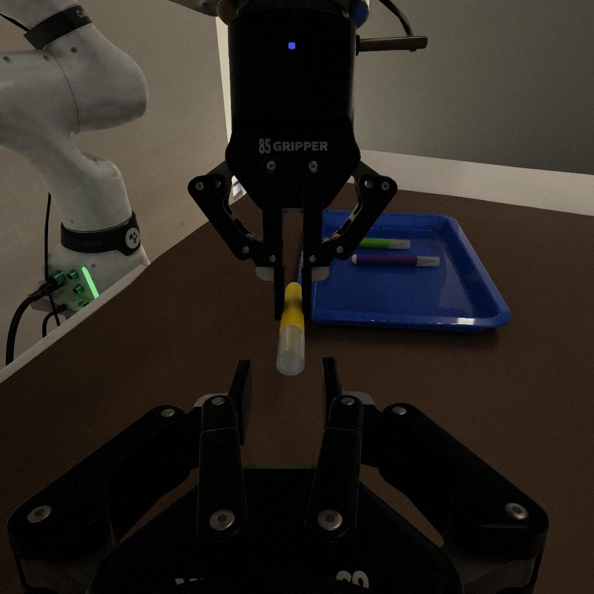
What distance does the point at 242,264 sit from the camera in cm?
63.7

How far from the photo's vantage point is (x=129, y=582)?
0.280 ft

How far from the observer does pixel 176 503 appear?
107mm

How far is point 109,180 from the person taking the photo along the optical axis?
0.624 meters

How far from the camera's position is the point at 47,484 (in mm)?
341

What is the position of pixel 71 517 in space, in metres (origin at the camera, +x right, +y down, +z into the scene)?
(-0.058, 0.056, 0.102)

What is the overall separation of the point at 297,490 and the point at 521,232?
76.6cm

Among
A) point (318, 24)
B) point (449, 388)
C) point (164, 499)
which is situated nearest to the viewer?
point (318, 24)

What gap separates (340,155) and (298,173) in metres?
0.028

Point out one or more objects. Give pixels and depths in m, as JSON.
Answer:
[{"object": "purple pen", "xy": [381, 260], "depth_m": 0.621}]

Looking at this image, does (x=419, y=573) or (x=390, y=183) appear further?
(x=390, y=183)

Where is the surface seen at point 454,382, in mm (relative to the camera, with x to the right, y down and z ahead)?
(171, 93, 433)

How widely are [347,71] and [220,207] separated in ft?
0.348

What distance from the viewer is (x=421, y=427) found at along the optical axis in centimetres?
13.2

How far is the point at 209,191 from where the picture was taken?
245 mm

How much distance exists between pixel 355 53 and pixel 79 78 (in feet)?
1.579

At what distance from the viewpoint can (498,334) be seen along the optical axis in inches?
19.54

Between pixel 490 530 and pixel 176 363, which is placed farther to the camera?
pixel 176 363
